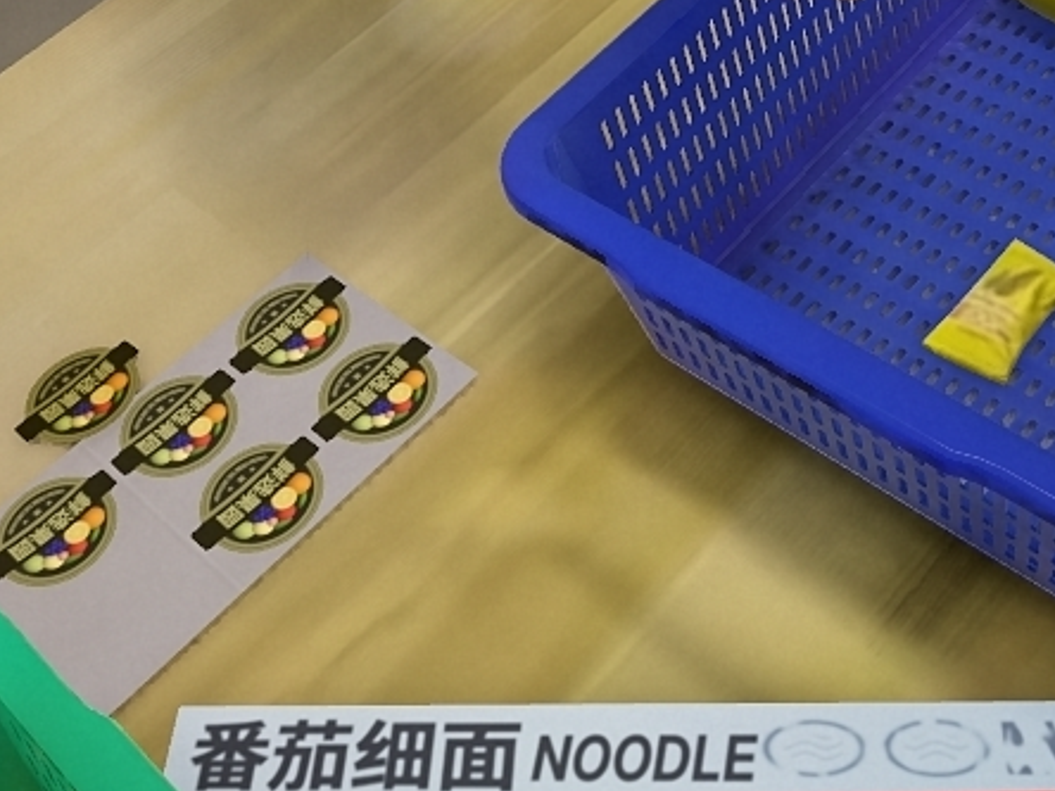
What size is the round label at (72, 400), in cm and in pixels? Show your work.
Real span: about 5.3 cm
Opposite edges: (19, 436), (132, 360)
Apparent span = sqrt((132 - 19)^2 + (436 - 360)^2) = 136 px
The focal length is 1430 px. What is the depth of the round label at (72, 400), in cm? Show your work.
Distance = focal length * real span / apparent span = 1430 * 5.3 / 136 = 55.7 cm
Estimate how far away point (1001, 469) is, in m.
0.378
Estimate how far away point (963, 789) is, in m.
0.406
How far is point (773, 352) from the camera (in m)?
0.412
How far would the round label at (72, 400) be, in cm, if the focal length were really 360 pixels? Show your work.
Distance = focal length * real span / apparent span = 360 * 5.3 / 136 = 14.0 cm
